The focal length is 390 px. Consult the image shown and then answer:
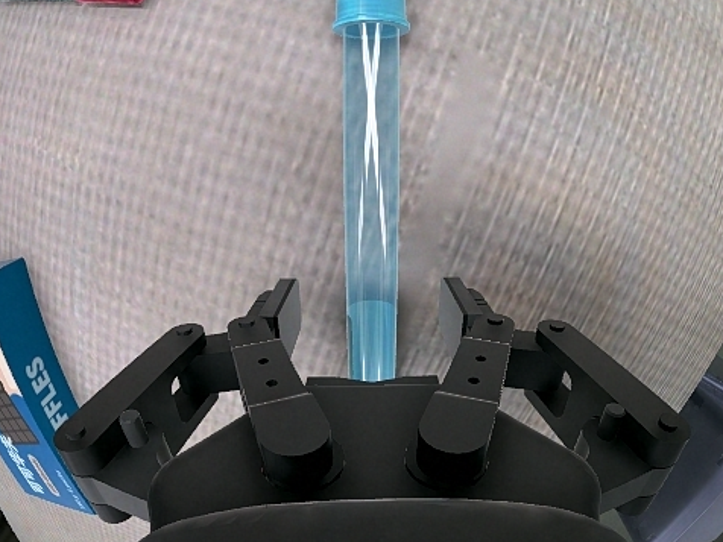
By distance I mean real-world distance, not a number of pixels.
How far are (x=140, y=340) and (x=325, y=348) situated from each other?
12.1 cm

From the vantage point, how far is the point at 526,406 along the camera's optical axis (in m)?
0.236

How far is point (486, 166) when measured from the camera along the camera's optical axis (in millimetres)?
185

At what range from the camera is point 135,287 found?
209 mm

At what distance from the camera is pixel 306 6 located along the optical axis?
159 mm

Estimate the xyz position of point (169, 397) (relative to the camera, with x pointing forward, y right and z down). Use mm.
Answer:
(89, -49, 32)

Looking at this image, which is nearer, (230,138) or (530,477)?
(530,477)

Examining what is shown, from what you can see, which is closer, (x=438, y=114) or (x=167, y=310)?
(x=438, y=114)

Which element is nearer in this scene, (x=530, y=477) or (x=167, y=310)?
(x=530, y=477)

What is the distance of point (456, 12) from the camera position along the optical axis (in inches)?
6.24

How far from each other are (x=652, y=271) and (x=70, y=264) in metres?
0.371

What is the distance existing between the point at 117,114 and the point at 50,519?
51.0 cm

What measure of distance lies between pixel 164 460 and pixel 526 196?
0.192m

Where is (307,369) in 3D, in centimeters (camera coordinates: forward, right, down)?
(22.5, -3.2, 5.8)

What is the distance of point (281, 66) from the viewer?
0.555 ft

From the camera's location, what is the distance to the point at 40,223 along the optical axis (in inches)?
7.69

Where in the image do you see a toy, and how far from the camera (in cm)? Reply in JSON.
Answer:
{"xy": [365, 172], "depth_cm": 16.0}

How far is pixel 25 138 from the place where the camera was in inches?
6.93
